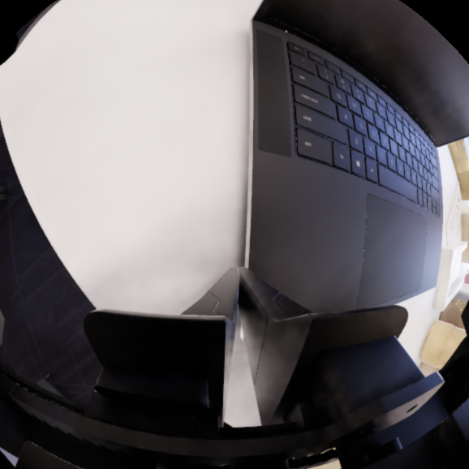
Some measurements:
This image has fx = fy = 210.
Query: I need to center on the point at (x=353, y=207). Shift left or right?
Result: right
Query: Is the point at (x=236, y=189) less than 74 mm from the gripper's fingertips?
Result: yep
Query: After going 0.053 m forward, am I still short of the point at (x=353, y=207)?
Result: nope
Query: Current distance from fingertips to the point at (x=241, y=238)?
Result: approximately 0.9 in
